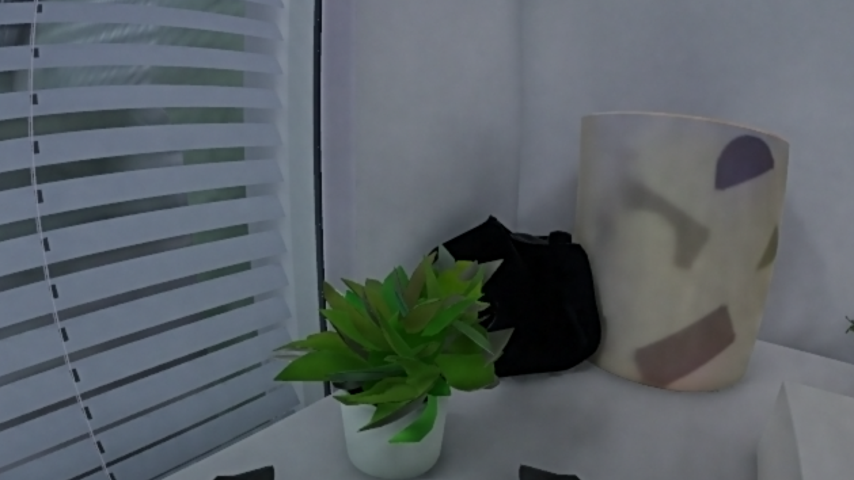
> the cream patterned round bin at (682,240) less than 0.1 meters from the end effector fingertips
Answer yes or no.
no
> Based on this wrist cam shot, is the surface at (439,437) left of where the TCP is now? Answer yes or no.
no
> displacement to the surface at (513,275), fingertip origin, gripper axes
0.093 meters right; 0.095 meters up; 0.146 meters forward
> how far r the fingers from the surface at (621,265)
~0.208 meters
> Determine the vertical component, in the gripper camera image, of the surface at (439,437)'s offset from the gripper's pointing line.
0.007 meters up
